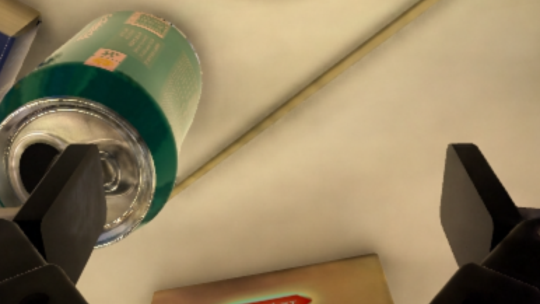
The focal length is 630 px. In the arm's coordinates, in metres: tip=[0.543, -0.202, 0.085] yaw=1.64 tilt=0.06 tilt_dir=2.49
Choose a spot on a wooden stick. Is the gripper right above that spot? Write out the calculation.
Wooden stick: pixel (427, 0)
Where the gripper would land: (267, 29)
Error right in the picture ≈ 0.077 m
Error up in the picture ≈ 0.014 m
Picture right, in the arm's axes = (cos(yaw), sin(yaw)) = (cos(1.64), sin(1.64)) = (-0.069, 0.998)
Picture up, in the arm's axes = (-sin(yaw), cos(yaw)) = (-0.998, -0.069)
Move = error right · picture right + error up · picture up = 0.077 · (-0.069, 0.998) + 0.014 · (-0.998, -0.069) = (-0.019, 0.076) m
Target = tip + move = (0.543, -0.202) + (-0.019, 0.076) = (0.524, -0.126) m
Length of the move = √((-0.019)² + 0.076²) = 0.078 m
Lined up (within 0.02 m)? 0.078 ≥ 0.02, so no
